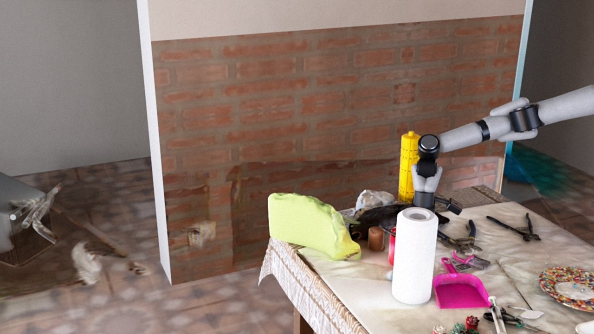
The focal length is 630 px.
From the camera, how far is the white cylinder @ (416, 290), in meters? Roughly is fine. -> Measured from the camera, the white cylinder @ (416, 290) is 1.5 m away.
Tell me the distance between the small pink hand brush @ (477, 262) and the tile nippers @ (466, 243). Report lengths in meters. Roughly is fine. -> The actual distance between the small pink hand brush @ (477, 262) and the tile nippers @ (466, 243) is close to 0.1 m.
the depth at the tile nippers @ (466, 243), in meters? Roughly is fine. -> The tile nippers @ (466, 243) is at a depth of 1.8 m.
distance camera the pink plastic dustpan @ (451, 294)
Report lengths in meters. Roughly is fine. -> In this image, the depth of the pink plastic dustpan @ (451, 294) is roughly 1.6 m.
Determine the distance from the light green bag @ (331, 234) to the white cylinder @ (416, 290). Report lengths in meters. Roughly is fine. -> The distance from the light green bag @ (331, 234) to the white cylinder @ (416, 290) is 0.3 m.
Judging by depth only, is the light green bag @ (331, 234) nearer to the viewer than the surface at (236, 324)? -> Yes
